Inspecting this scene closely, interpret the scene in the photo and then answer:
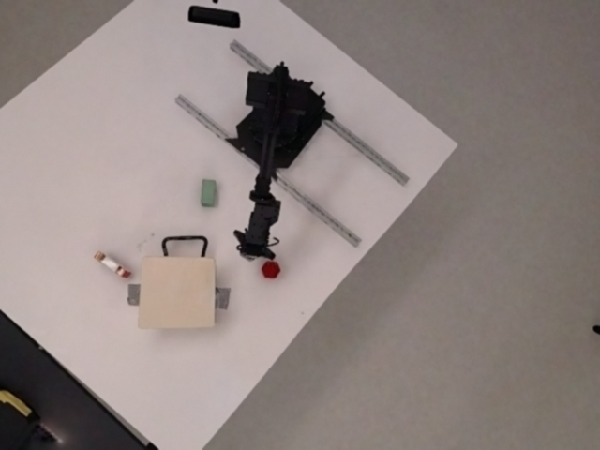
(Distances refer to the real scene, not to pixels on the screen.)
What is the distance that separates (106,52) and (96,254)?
519mm

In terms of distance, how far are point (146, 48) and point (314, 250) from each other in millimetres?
675

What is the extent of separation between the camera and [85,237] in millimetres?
1053

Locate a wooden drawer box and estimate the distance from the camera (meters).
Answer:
[190,285], 0.956 meters

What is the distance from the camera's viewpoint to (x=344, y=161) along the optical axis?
117.1cm

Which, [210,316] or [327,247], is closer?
[210,316]

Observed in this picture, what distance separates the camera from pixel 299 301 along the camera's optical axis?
108.0 centimetres

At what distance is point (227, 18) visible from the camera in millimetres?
810

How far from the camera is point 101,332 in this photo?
1013mm

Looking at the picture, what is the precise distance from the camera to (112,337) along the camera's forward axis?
1.013 metres

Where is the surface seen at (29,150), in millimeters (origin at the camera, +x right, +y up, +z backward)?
(-641, 177, -1081)

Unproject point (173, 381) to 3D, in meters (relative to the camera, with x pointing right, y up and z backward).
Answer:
(-0.279, -0.345, -1.009)

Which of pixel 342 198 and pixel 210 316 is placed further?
pixel 342 198

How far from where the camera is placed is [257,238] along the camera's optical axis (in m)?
0.845

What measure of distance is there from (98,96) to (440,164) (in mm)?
885

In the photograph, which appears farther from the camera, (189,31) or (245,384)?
(189,31)

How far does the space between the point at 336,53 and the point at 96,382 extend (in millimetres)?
1001

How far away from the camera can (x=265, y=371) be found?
103.6cm

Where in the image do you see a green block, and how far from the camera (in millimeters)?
[209, 187], 1084 millimeters
